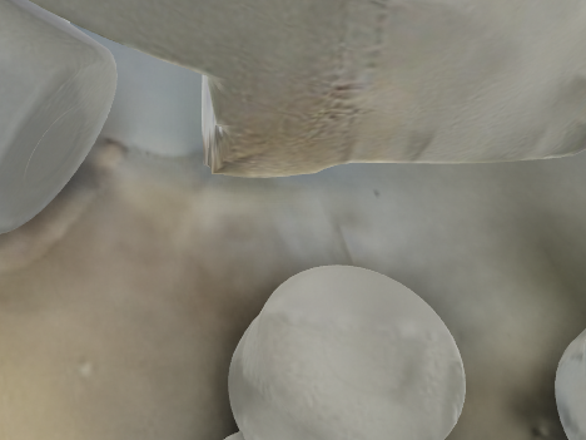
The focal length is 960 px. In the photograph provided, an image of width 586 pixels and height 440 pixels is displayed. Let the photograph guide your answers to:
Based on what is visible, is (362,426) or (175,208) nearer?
(362,426)

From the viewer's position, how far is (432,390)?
0.229 m

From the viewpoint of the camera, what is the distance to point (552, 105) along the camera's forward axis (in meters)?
0.252

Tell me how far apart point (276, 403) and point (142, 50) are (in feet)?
0.280

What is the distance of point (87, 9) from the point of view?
213 mm

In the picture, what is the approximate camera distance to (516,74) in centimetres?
22.7

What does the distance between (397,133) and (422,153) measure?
18 mm

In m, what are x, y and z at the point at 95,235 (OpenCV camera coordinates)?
(-0.053, 0.004, 0.257)

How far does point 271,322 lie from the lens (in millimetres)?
226

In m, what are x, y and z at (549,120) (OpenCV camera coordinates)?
(0.069, -0.027, 0.259)

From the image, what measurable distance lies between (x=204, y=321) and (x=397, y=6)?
0.334ft

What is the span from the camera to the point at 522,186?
0.318 m

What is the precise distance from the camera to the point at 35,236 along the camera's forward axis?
0.251 metres

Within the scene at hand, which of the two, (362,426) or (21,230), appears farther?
(21,230)

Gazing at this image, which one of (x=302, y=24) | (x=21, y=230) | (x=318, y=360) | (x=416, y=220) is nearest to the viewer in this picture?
(x=302, y=24)

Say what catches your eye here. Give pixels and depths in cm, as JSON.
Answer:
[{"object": "white cap", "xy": [303, 374], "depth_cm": 22.0}]

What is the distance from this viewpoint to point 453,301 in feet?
0.923

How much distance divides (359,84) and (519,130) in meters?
0.063
